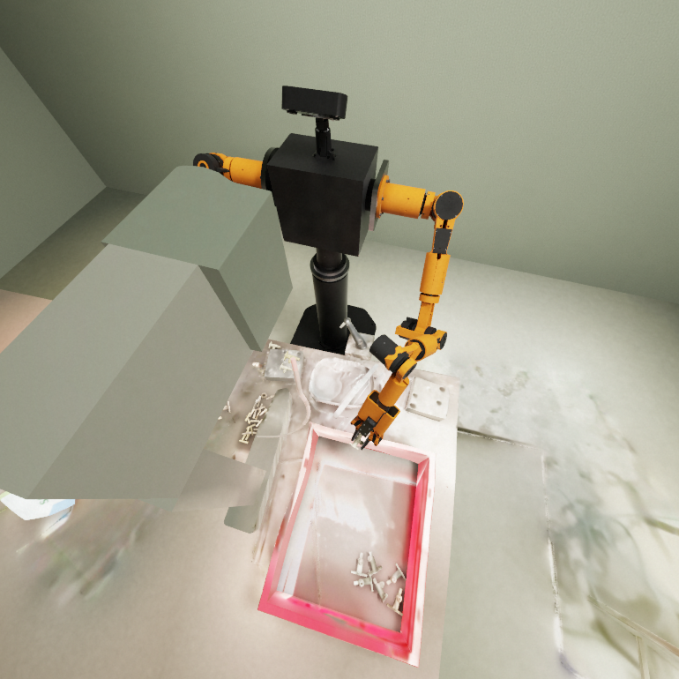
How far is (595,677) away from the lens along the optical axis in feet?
4.33

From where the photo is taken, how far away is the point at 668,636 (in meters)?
1.38

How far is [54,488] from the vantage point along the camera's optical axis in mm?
269

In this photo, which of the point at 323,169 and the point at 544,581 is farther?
the point at 544,581

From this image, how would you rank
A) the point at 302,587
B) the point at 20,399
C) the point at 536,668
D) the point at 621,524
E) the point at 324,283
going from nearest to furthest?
the point at 20,399
the point at 302,587
the point at 324,283
the point at 536,668
the point at 621,524

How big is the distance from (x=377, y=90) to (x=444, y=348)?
1.72 metres

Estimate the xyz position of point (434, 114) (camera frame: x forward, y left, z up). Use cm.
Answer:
(169.5, -58.1, 138.2)

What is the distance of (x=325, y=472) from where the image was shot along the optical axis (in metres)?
0.96

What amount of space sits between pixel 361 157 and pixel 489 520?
1898 mm

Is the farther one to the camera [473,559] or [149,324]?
[473,559]

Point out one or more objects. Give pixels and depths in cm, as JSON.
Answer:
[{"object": "red crate", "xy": [324, 597], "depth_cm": 81.2}, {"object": "grey block", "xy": [273, 367], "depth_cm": 114.8}, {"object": "grey machine", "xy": [158, 376], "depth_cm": 36.0}]

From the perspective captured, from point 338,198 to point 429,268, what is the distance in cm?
32.6

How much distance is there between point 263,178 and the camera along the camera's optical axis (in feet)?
2.73

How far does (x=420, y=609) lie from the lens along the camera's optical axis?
28.34 inches

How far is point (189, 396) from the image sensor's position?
0.43 metres

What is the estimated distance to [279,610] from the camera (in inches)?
28.34

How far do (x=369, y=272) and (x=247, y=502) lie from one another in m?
2.04

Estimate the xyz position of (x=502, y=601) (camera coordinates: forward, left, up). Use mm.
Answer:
(1446, -818, -1304)
